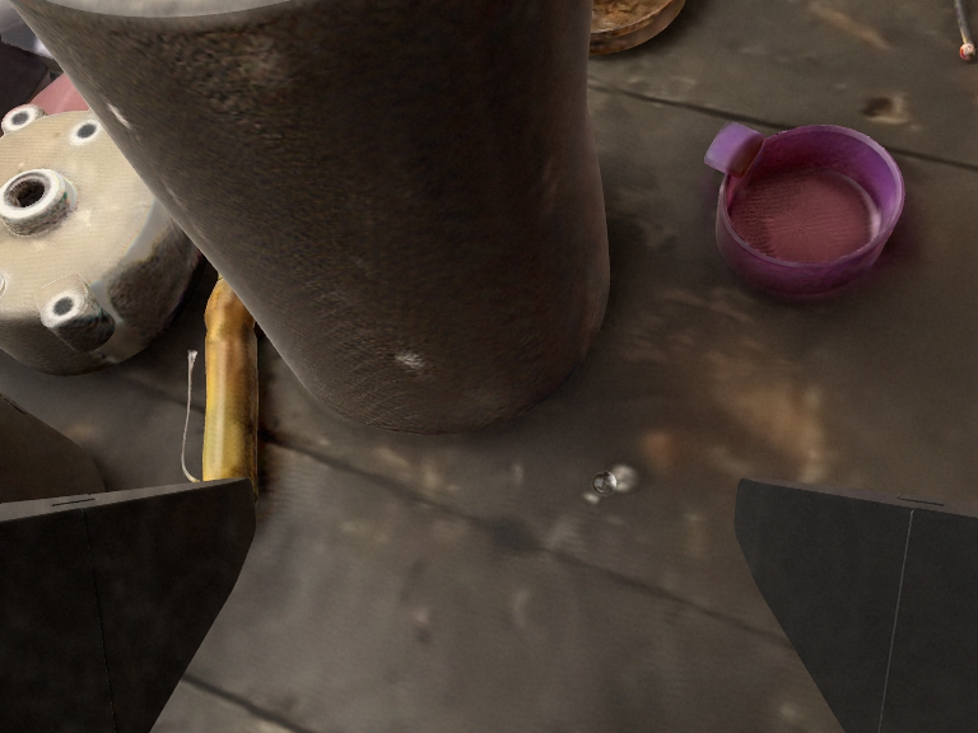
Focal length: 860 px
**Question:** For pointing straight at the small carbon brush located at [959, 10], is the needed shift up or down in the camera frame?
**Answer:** up

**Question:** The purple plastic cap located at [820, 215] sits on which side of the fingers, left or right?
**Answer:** right

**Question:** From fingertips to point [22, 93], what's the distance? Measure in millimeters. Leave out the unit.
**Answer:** 293

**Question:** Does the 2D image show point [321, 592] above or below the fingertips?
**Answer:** below

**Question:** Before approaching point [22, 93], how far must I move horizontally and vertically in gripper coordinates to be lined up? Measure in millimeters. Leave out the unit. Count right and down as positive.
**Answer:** [-185, -73]

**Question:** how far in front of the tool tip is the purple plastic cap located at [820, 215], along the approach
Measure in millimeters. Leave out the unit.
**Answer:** 133

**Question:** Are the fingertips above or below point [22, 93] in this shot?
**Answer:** below

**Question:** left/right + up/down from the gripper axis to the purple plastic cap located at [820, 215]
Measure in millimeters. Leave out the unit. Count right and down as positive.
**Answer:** [104, -35]

